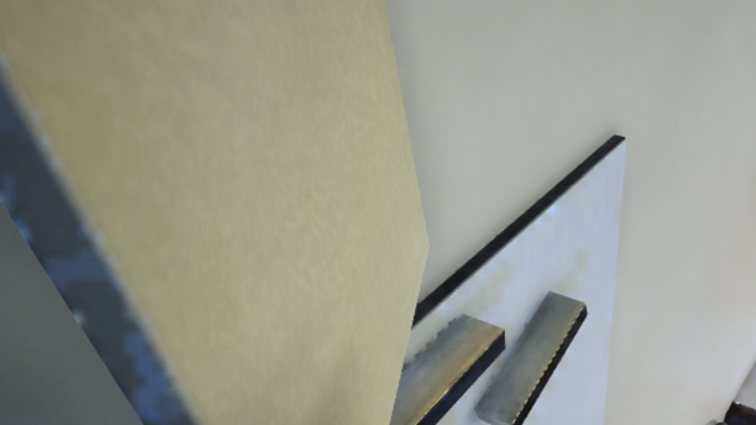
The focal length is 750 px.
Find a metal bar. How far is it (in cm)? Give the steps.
Location: (416, 388)
Endpoints: (408, 366), (452, 406)
Apparent size = sqrt((452 - 408)**2 + (406 - 366)**2) = 59 px
True size ~ 1.8 cm
Depth = focal length * true size / apparent size = 750 * 1.8 / 59 = 22.9 cm
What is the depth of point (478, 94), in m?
0.22
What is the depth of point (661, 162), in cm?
38.1
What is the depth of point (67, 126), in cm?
6.4
